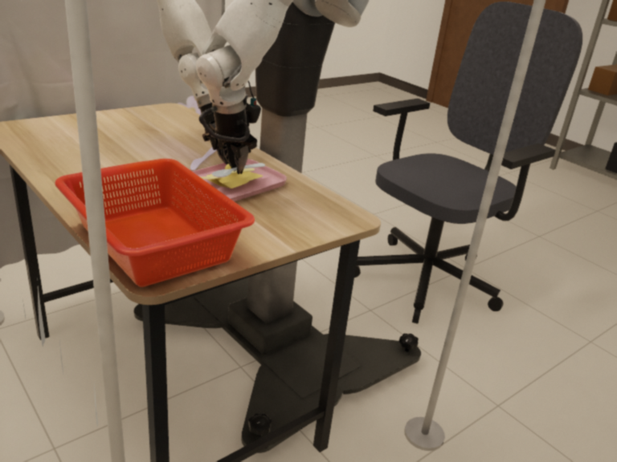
**Question:** For the red plastic basket at (154, 247) and pixel (253, 240), which is farther from the camera?
**Answer:** Pixel (253, 240).

**Question:** Pixel (182, 309) vs pixel (153, 326), which is nearer the lens?
**Answer:** Pixel (153, 326).

**Question:** please estimate depth for pixel (450, 270)
No need to be exact. Spell it out.
**Answer:** Two hundred forty centimetres.

**Question:** Depth reading at pixel (392, 192)? No need to be exact. Spell it out.
**Answer:** Two hundred twenty-two centimetres.

**Question:** How far are the red plastic basket at (154, 247) and pixel (319, 339) from each other? No need to be exact. Spell it out.
**Answer:** One hundred sixteen centimetres.

**Question:** Say which is more distant from the camera: pixel (459, 84) or pixel (319, 339).
**Answer:** Pixel (459, 84).

**Question:** Not the pixel distance, the real one: how far is pixel (253, 240) from pixel (182, 309)? No need to be exact. Spell it out.
**Answer:** Ninety-nine centimetres.

